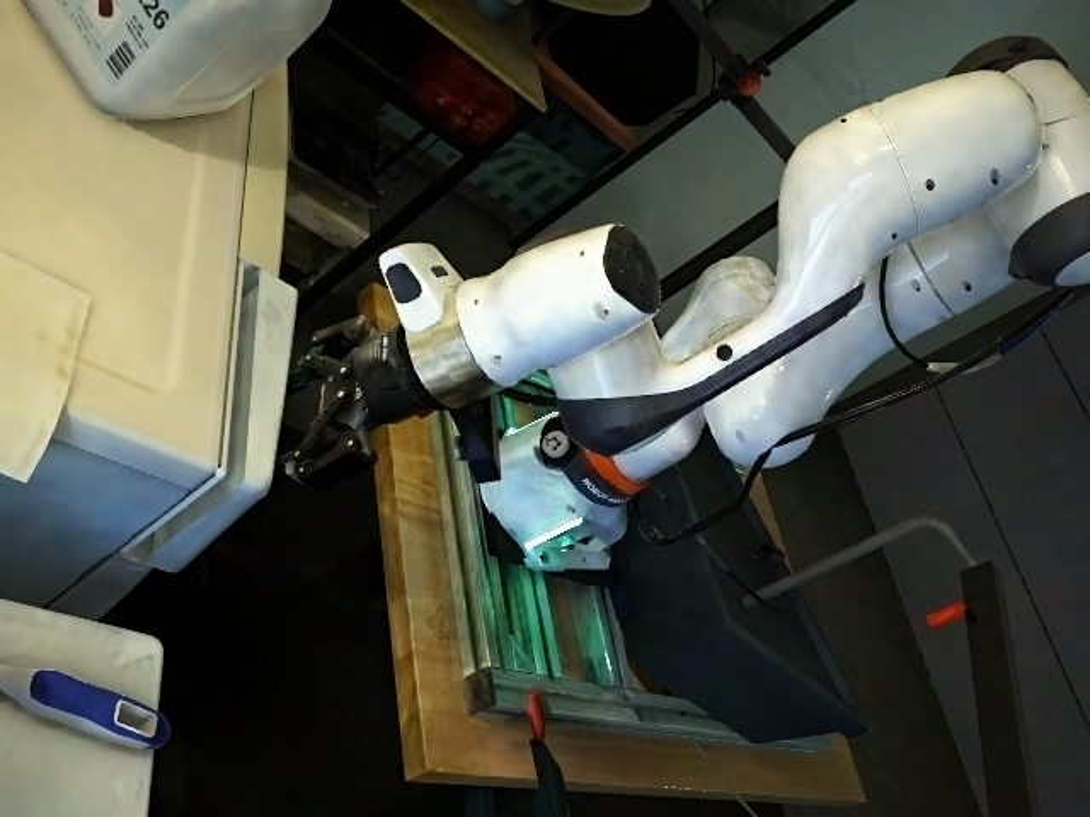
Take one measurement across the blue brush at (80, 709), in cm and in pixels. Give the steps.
Actual span ≈ 2.8 cm
Opposite edges: (74, 727), (91, 684)
Span in the image = √((91 - 74)² + (727 - 684)²) = 46 px
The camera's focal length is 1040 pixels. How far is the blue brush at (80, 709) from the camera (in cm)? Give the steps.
Depth = focal length · actual span / span in the image = 1040 · 2.8 / 46 = 63.3 cm
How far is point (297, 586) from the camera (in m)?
1.971
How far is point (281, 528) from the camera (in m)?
2.168
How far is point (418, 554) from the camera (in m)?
1.134
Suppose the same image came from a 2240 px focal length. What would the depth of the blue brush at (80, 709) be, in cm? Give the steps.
Depth = focal length · actual span / span in the image = 2240 · 2.8 / 46 = 136.3 cm
